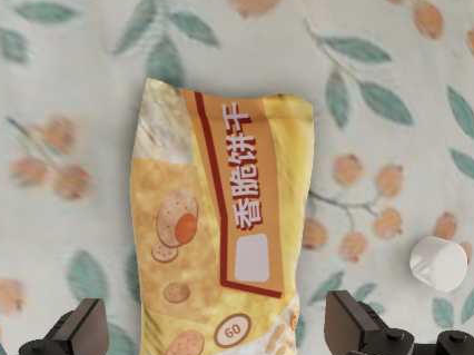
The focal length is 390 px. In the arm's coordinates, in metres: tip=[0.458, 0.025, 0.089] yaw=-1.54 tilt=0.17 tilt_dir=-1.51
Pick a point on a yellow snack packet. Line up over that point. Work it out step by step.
Yellow snack packet: pixel (211, 258)
Spot straight below the gripper: (201, 279)
Offset right in the picture ≈ 0.006 m
Offset up in the picture ≈ 0.010 m
Picture right, in the arm's axes = (cos(yaw), sin(yaw)) = (cos(-1.54), sin(-1.54)) = (0.031, -1.000)
Picture up, in the arm's axes = (-sin(yaw), cos(yaw)) = (1.000, 0.031)
Move = offset right * picture right + offset up * picture up = 0.006 * (0.031, -1.000) + 0.010 * (1.000, 0.031) = (0.010, -0.006) m
Target = tip + move = (0.458, 0.025) + (0.010, -0.006) = (0.468, 0.019) m
Distance to move = sqrt(0.010^2 + (-0.006)^2) = 0.012 m
Lined up to begin with (within 0.02 m)? 0.012 < 0.02, so yes
